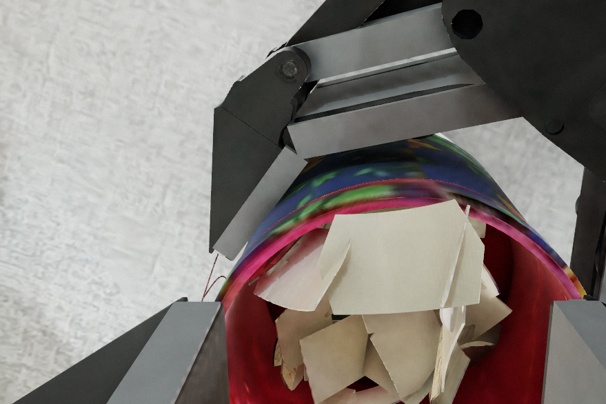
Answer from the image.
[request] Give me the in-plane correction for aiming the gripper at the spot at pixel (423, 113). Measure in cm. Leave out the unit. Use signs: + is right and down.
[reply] (0.9, -3.2)
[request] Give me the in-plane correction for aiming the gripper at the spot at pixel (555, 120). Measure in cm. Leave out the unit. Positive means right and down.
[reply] (2.9, -3.4)
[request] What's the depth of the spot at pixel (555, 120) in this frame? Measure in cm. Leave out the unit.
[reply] 8.5
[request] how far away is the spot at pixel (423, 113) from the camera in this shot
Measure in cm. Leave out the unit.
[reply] 10.1
